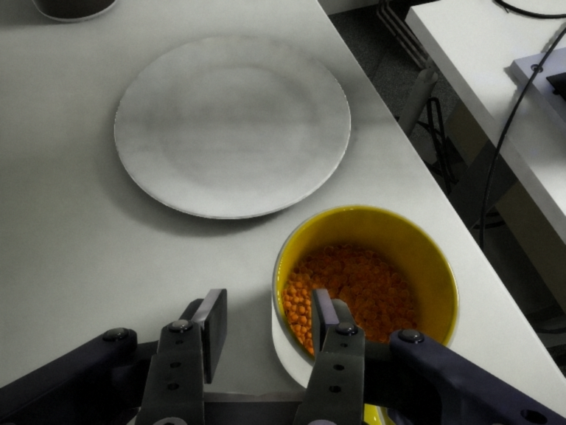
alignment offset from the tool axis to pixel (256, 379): Left by 1.0 cm, down by 7.0 cm
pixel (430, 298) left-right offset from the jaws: Right by 7.9 cm
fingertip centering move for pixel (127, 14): Left by 15.4 cm, up by 21.3 cm
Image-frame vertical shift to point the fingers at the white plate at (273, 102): Up
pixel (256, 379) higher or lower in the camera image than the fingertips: Lower
